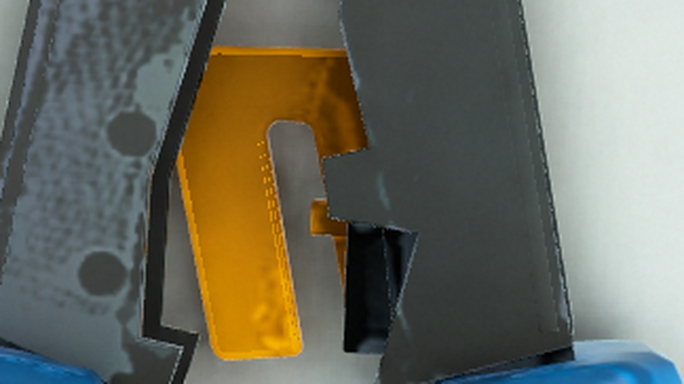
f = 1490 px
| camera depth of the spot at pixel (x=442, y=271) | 0.154 m. |
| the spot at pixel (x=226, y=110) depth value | 0.170 m. |
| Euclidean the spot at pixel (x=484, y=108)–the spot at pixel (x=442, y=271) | 0.017 m. |
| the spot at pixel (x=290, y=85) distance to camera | 0.169 m. |
